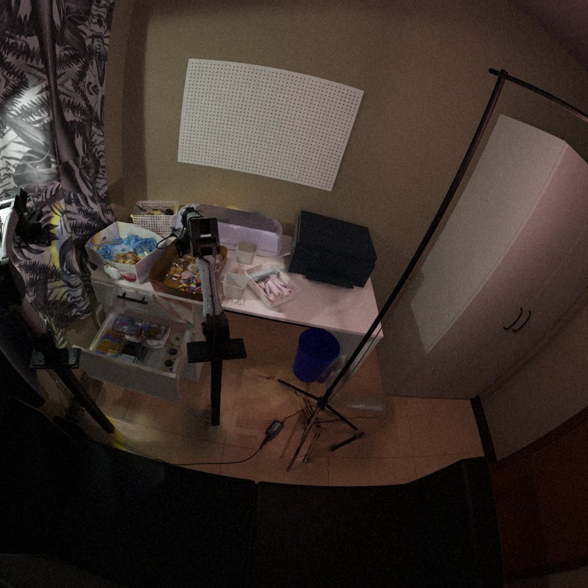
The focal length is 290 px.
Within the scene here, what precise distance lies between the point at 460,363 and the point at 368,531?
1154 mm

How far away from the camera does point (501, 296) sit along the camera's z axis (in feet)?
3.873

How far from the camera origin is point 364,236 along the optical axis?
4.839 ft

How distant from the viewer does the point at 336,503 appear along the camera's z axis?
95.0 centimetres

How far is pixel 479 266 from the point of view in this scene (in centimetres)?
118.4

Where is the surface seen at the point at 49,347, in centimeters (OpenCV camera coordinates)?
(-81.1, 17.8, 70.2)

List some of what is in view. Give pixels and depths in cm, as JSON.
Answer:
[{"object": "white plastic basket", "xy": [173, 218], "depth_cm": 131.3}, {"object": "dark printer", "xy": [344, 259], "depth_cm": 134.2}, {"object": "brown cardboard box", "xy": [163, 262], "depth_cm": 118.9}, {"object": "blue bin", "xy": [308, 362], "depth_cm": 165.4}, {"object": "white drawer", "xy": [151, 306], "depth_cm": 117.6}]

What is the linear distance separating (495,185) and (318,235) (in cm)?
93.4

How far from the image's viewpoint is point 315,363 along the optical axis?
1640 millimetres

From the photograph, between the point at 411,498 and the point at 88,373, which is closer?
the point at 411,498

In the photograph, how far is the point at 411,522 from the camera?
910 mm

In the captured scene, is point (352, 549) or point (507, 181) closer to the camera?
point (352, 549)

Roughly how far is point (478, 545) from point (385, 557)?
14.98 inches

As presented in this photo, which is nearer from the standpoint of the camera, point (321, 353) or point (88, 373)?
point (88, 373)

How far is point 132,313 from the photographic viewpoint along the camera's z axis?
1.430m

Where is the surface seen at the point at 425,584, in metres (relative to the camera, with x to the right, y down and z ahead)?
(0.571, 1.258, 0.695)

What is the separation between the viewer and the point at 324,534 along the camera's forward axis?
33.21 inches

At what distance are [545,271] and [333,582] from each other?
5.490 ft
